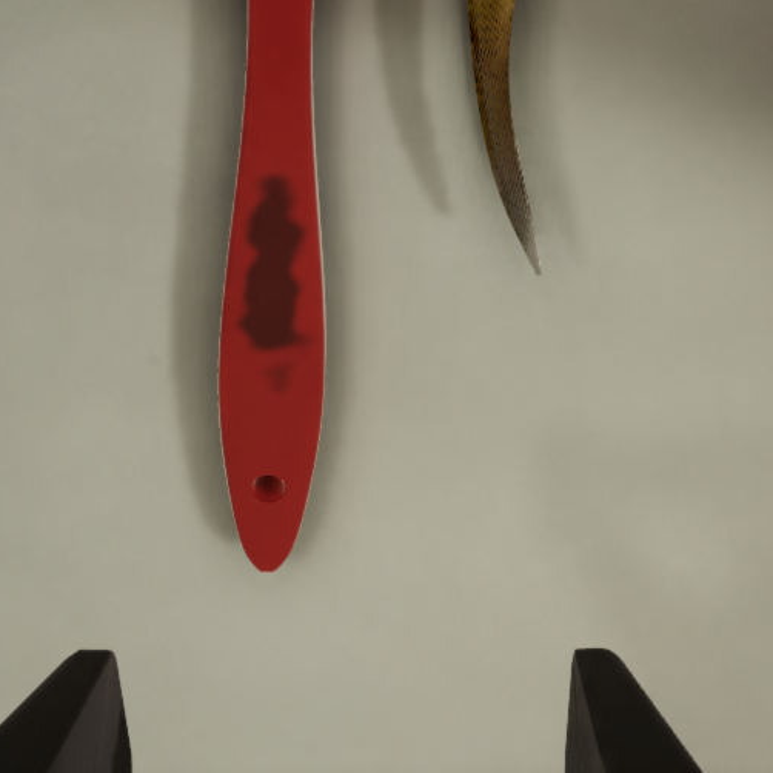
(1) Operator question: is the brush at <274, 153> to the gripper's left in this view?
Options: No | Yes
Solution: Yes
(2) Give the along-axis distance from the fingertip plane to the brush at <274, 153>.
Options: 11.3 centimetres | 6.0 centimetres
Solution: 6.0 centimetres
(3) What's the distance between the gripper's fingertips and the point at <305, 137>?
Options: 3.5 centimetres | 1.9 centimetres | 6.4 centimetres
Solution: 6.4 centimetres
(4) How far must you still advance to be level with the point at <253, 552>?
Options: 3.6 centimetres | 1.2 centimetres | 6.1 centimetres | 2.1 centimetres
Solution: 6.1 centimetres
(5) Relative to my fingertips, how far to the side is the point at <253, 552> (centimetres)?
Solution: 1.6 centimetres to the left
